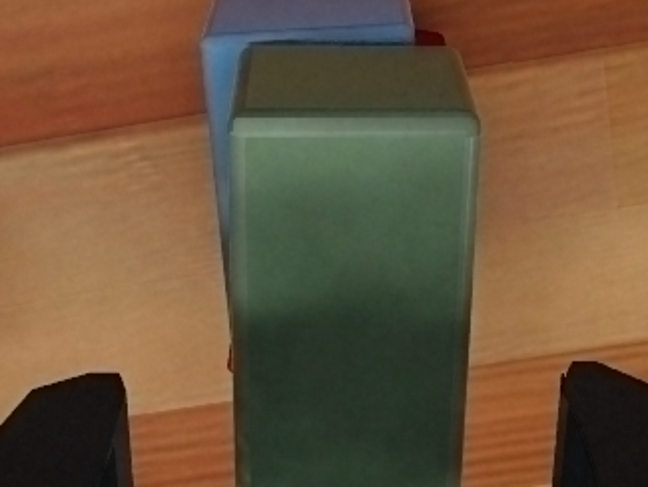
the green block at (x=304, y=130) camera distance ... 15 cm
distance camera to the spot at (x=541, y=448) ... 28 cm
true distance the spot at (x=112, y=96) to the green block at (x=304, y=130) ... 10 cm
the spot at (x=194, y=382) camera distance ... 27 cm
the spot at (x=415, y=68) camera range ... 17 cm
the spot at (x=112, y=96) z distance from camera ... 25 cm
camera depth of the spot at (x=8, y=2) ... 24 cm
